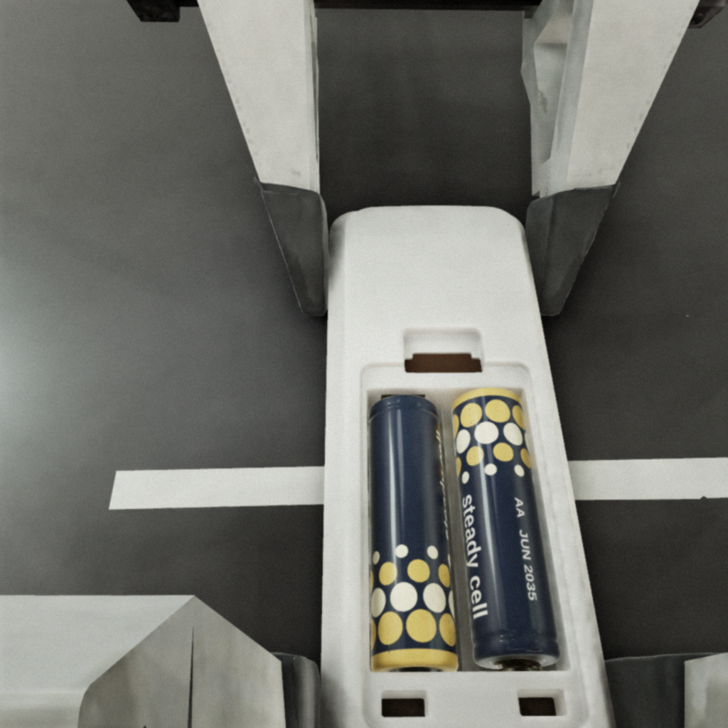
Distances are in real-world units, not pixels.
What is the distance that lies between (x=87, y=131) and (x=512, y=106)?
0.427 ft

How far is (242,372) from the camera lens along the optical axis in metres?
0.164

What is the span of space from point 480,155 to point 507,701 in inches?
5.83

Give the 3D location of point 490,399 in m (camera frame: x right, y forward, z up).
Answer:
(0.025, 0.133, -0.007)

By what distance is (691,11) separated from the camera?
0.449 feet

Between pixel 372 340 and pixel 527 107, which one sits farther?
pixel 527 107

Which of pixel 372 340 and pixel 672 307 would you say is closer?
pixel 372 340

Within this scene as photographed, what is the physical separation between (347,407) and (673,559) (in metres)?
0.073

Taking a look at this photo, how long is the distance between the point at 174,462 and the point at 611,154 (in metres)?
0.117

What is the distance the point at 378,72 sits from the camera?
0.221 m

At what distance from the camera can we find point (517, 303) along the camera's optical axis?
145mm

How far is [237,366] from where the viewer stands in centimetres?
16.5

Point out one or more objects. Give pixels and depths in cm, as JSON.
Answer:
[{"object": "white strip", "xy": [275, 480], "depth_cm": 15.0}, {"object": "battery", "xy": [402, 625], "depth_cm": 11.0}]

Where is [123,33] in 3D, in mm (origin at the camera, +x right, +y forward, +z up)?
(-82, 235, 113)

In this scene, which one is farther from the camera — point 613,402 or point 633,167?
point 633,167

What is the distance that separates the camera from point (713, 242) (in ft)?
0.595

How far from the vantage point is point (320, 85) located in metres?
0.218

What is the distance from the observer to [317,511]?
14.6 centimetres
